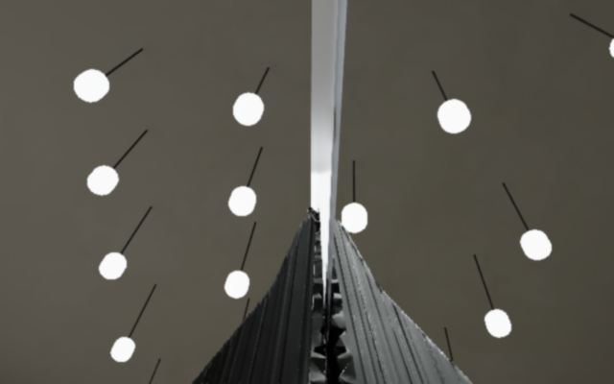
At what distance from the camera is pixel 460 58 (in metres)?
1.791

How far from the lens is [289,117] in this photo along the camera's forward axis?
1.972 metres

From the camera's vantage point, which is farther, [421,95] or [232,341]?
[421,95]

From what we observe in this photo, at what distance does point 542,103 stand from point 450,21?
498 mm

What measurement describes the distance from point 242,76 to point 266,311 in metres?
1.901

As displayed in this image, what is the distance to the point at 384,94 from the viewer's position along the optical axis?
6.196ft

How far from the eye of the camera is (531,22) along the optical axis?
1707 mm

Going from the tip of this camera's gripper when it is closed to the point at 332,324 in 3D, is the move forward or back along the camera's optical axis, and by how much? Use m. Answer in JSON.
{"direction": "back", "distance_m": 0.047}

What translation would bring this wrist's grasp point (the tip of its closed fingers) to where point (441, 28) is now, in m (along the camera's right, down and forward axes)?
(0.488, -0.606, 1.625)

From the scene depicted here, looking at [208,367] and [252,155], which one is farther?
[252,155]

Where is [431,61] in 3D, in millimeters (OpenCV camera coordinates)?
(470, -492, 1807)

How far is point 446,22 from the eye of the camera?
5.674ft

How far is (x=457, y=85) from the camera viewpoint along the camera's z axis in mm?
1848

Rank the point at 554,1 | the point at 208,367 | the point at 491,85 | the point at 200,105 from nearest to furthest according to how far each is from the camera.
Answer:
the point at 208,367 → the point at 554,1 → the point at 491,85 → the point at 200,105

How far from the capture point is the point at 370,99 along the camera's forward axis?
1.903m

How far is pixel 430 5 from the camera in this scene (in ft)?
5.588

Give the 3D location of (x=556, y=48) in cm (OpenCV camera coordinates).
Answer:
(91.4, -52.5, 174.6)

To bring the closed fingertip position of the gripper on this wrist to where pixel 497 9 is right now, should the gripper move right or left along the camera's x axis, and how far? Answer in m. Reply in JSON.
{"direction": "right", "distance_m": 0.672}

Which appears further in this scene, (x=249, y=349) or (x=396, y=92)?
(x=396, y=92)

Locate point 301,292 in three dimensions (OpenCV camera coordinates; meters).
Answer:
(-0.001, 0.016, 0.078)

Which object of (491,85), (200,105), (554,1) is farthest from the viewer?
(200,105)

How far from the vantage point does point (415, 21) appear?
68.35 inches

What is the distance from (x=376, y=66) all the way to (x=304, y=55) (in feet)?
0.918

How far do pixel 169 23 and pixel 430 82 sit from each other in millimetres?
1022

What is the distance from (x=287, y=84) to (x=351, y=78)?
255mm

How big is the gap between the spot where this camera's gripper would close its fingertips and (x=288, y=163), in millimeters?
1976

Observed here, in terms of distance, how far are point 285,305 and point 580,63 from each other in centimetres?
203.7
